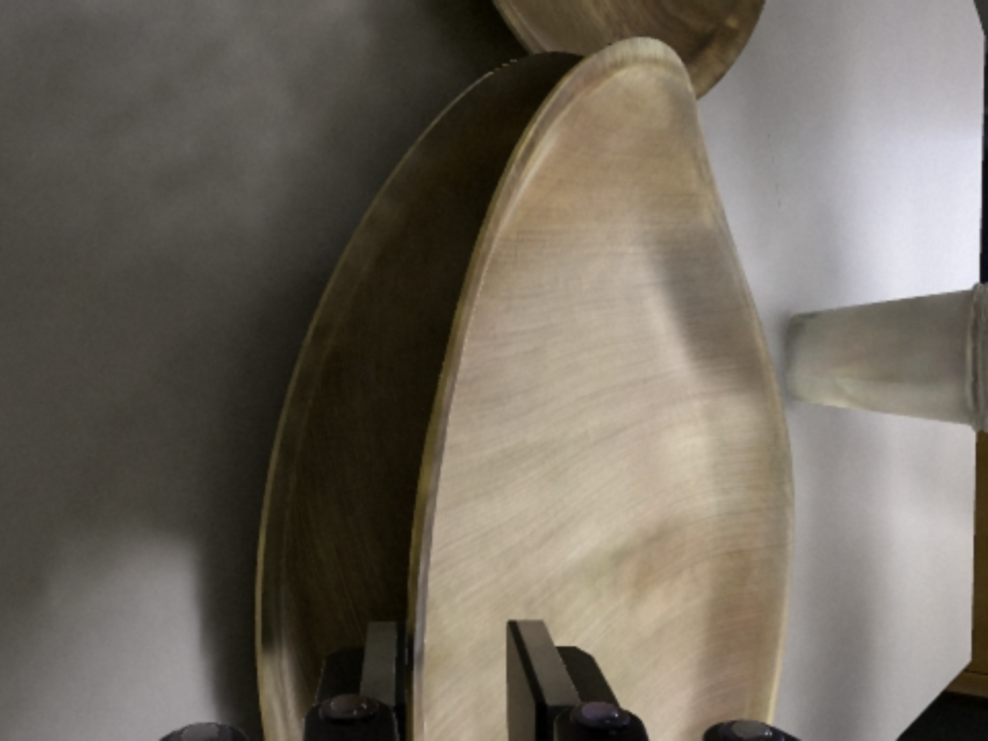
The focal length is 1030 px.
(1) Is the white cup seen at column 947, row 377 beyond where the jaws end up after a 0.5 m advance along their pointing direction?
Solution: no
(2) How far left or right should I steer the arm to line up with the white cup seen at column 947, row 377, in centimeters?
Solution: right: 24.7
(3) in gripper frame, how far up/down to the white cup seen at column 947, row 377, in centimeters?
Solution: up: 1.9
